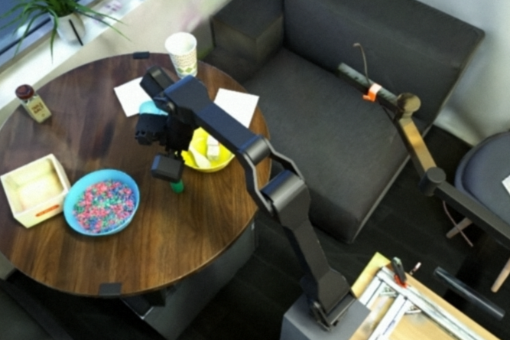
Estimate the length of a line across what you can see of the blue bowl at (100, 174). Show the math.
Real size ≈ 17.0 cm
Opposite edges: (64, 202), (138, 202)
Size in pixels = 138 - 64 = 74 px
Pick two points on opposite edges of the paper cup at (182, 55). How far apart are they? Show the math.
Real size ≈ 7.4 cm
Opposite edges: (169, 56), (196, 55)
Size in pixels = √((196 - 169)² + (56 - 55)²) = 27 px
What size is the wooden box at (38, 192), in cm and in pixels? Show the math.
Real size ≈ 14.5 cm
Opposite edges: (26, 164), (49, 217)
Size in pixels = √((49 - 26)² + (217 - 164)²) = 58 px
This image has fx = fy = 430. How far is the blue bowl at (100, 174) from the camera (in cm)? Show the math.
Depth = focal length × real size / size in pixels = 430 × 17.0 / 74 = 98.8 cm
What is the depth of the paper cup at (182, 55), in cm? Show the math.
Depth = focal length × real size / size in pixels = 430 × 7.4 / 27 = 117.9 cm
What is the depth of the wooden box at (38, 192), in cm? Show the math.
Depth = focal length × real size / size in pixels = 430 × 14.5 / 58 = 107.5 cm
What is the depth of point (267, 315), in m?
1.97
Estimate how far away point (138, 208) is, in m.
1.07
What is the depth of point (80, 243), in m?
1.02
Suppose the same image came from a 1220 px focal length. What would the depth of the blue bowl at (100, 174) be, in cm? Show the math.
Depth = focal length × real size / size in pixels = 1220 × 17.0 / 74 = 280.3 cm
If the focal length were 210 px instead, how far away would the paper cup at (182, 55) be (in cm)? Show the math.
Depth = focal length × real size / size in pixels = 210 × 7.4 / 27 = 57.6 cm
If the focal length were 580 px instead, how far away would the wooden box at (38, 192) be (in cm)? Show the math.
Depth = focal length × real size / size in pixels = 580 × 14.5 / 58 = 145.0 cm
